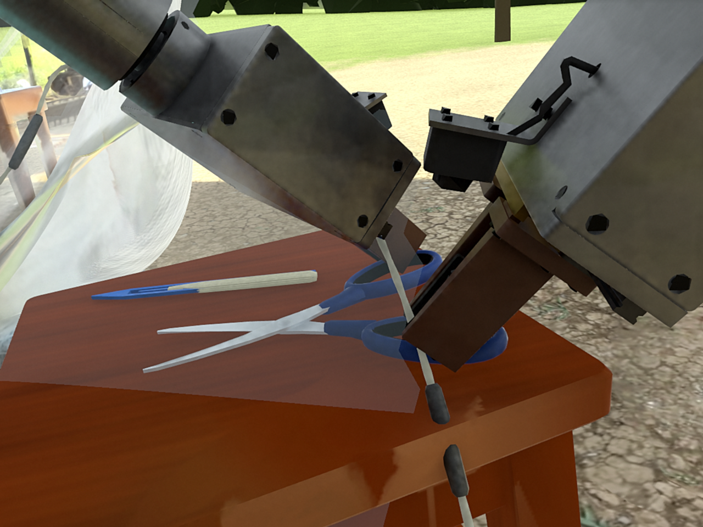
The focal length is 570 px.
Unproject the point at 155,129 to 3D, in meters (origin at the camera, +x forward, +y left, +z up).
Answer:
(0.293, 0.100, 0.068)

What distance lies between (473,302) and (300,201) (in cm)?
7.5

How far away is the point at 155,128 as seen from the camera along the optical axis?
0.29 metres

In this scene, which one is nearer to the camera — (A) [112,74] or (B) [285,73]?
(B) [285,73]

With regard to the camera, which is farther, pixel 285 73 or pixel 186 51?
pixel 186 51

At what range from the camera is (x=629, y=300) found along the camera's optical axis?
0.15m

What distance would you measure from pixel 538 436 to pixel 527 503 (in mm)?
47

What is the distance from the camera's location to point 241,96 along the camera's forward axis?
19.1 cm

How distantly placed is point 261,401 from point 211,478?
0.05 m

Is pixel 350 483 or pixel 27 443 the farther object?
pixel 27 443

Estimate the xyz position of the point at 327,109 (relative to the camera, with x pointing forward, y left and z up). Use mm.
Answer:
(209, 9, 56)

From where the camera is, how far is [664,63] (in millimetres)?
138

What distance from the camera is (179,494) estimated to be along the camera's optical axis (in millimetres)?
200

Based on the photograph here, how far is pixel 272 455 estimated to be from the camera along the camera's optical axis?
0.698 feet

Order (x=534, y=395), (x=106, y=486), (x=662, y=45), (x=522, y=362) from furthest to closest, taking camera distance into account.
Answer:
(x=522, y=362)
(x=534, y=395)
(x=106, y=486)
(x=662, y=45)

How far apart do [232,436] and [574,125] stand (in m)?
0.17

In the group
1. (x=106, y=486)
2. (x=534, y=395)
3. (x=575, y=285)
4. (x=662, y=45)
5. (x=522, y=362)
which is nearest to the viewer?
(x=662, y=45)

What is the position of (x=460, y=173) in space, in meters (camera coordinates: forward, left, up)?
(0.199, -0.038, 0.031)

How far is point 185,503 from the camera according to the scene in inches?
7.69

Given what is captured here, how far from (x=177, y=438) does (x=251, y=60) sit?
0.15 meters

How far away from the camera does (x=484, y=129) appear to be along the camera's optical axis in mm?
194

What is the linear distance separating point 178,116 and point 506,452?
0.18 metres

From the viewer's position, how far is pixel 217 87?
0.20 meters
